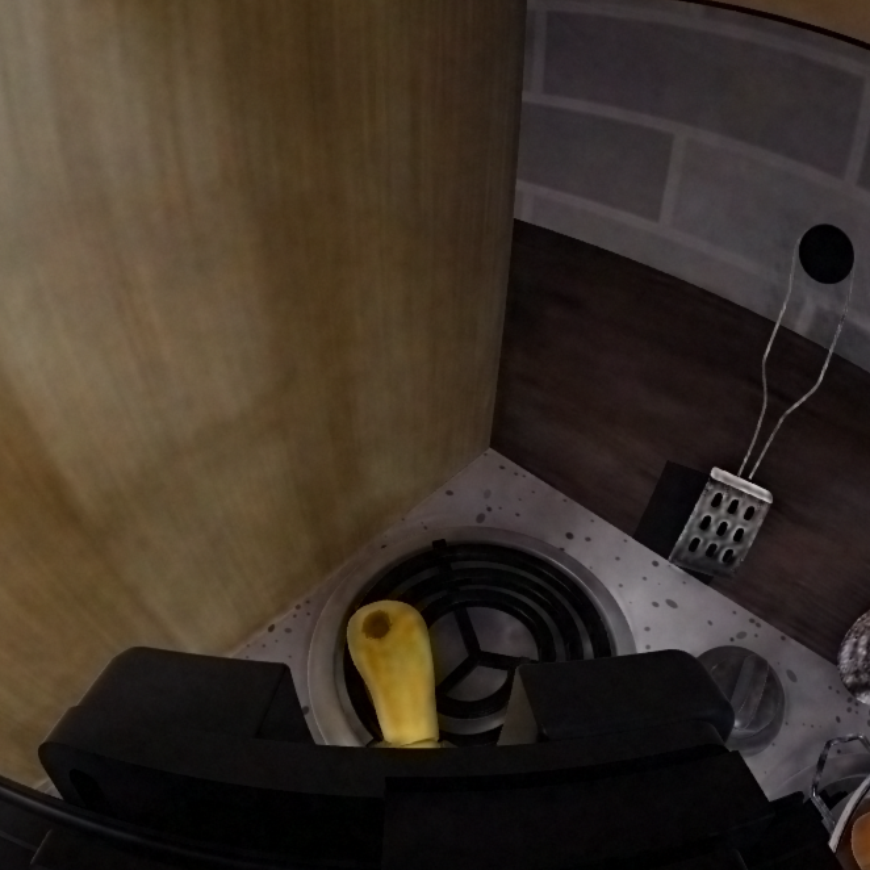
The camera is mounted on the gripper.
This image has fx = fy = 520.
<question>I need the offset from my fingertips to the silver hanging utensil at x=694, y=560 along my own left/right, up/down and forward/back axes. Answer in centimetres.</question>
<answer>right: 11.4 centimeters / up: 2.8 centimeters / forward: 6.2 centimeters</answer>
